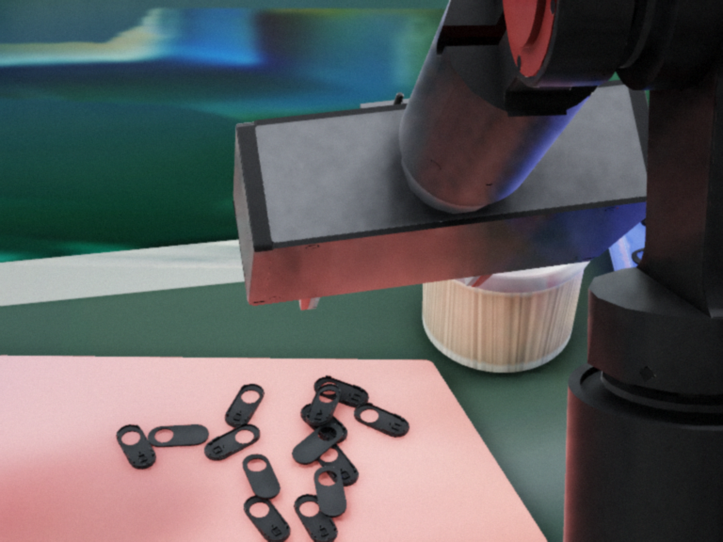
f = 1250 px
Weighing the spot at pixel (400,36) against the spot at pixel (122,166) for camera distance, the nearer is the spot at pixel (122,166).
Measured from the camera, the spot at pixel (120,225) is 83.2cm away.
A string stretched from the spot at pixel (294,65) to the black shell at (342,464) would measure 42.3cm.
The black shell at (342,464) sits 65.4cm from the camera.
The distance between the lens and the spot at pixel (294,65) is 98.2cm.
